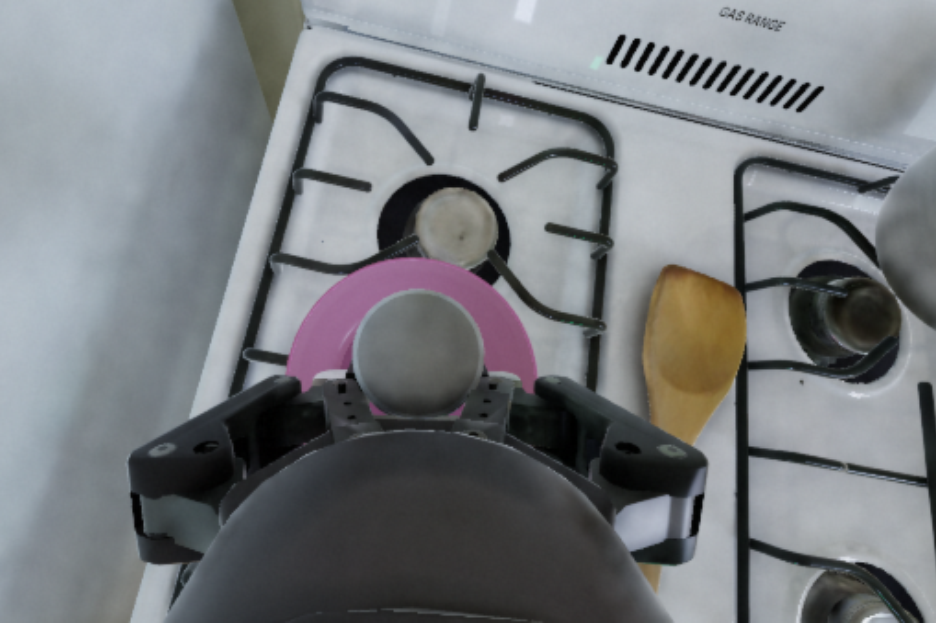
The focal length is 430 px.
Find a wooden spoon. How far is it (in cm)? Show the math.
Position in the image: (672, 357)
Edge pixels: (644, 345), (739, 369)
Size in the image = √((739 − 644)² + (369 − 345)²) = 98 px
Physical size ≈ 6.6 cm
Depth = focal length × physical size ÷ size in the image = 430 × 6.6 ÷ 98 = 29.0 cm
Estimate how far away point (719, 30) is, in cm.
29.0
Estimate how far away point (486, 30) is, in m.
0.306
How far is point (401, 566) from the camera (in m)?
0.040
